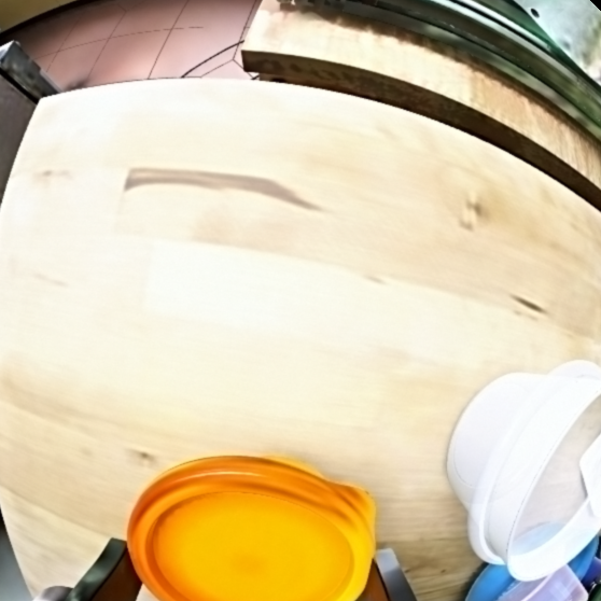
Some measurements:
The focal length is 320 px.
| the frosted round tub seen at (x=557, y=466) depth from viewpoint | 12 cm |
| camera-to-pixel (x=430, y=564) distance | 13 cm |
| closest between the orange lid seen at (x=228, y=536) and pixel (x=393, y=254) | the orange lid seen at (x=228, y=536) |
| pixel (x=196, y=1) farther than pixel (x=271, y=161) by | 92 cm |
